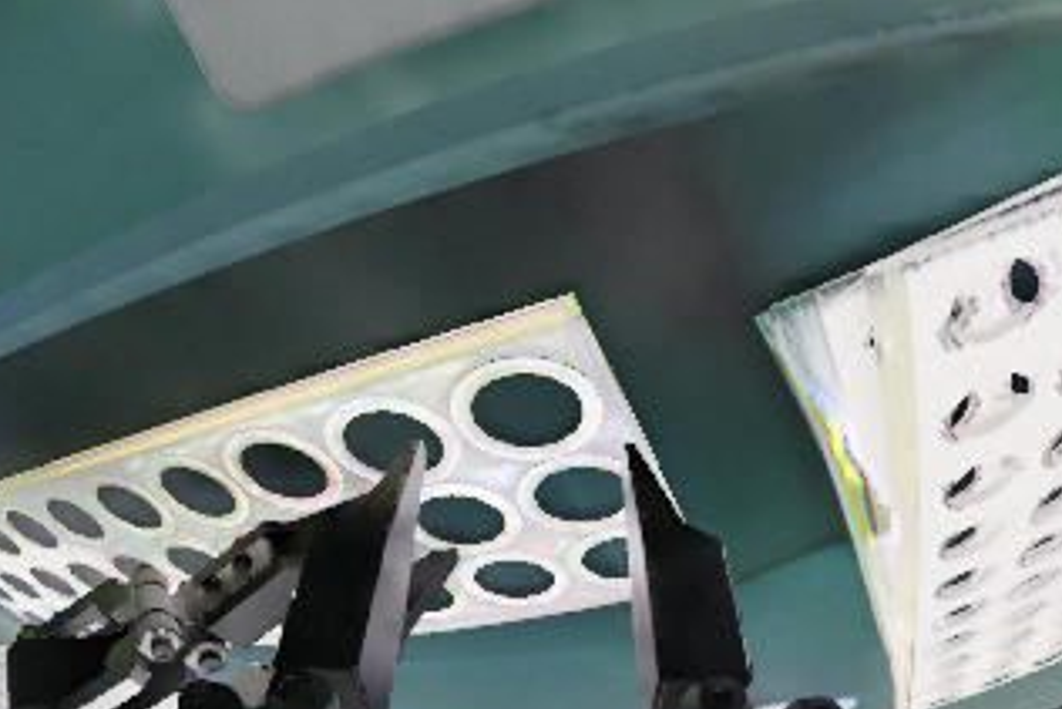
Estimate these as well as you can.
How much jaw opening does the white ring @ (576, 438) require?
3 centimeters
Tell me how far it is between the white holed sheet @ (183, 441) and the white ring @ (576, 438).
10 centimeters
